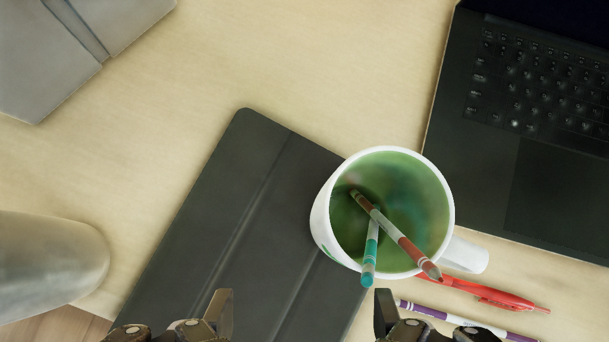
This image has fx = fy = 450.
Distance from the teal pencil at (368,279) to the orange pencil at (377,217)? 10.7 centimeters.
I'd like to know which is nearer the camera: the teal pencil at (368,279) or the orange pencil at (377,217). The teal pencil.
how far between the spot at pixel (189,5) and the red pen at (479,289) 41.1 centimeters.
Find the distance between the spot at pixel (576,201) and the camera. 45.2 centimeters.
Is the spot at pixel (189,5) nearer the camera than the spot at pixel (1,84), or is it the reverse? The spot at pixel (1,84).
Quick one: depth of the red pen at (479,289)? 43.2 centimeters.
